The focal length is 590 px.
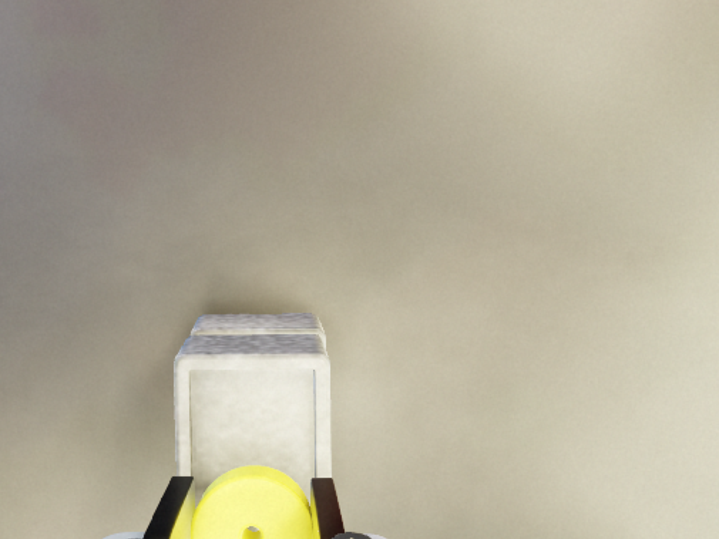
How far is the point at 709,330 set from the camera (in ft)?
0.891

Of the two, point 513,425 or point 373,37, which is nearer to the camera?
point 373,37

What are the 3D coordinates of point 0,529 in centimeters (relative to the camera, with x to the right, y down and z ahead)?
(-15.2, 11.0, 23.5)

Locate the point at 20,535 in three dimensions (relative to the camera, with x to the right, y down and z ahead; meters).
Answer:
(-0.144, 0.112, 0.237)

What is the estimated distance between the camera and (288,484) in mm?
174

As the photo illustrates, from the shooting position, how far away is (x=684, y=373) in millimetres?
272

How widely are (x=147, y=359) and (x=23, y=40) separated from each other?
0.456ft

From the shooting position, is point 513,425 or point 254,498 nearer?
point 254,498

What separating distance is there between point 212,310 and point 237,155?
65 mm

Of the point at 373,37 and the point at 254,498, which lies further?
the point at 373,37

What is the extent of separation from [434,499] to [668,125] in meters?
0.181

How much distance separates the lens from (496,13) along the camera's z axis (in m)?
0.239

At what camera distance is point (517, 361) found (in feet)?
0.855

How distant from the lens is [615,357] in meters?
0.267

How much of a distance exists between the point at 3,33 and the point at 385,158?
0.532ft

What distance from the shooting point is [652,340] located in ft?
0.881

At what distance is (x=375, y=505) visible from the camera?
260 mm
